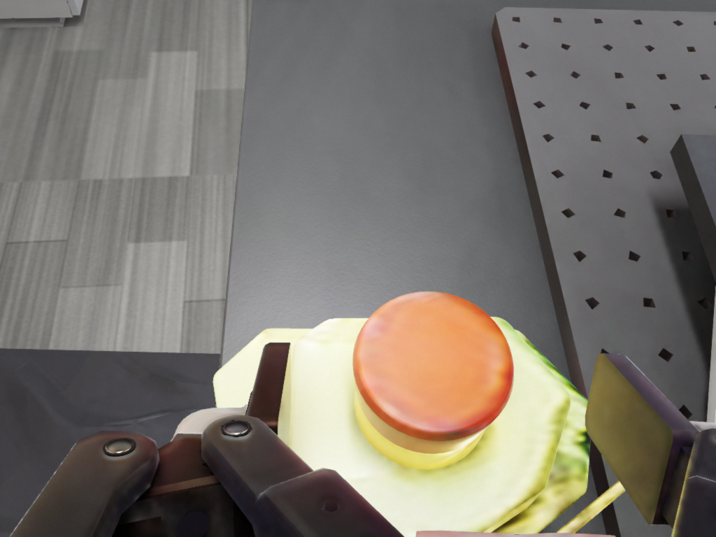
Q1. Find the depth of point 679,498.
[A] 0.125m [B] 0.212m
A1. A

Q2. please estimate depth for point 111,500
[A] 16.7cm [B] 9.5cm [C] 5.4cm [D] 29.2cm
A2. B

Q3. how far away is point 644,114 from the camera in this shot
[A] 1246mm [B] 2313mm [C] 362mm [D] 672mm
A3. C

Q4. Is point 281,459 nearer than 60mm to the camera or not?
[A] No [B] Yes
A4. A

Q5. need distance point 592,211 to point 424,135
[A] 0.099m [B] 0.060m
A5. A

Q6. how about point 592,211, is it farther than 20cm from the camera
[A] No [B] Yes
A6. B

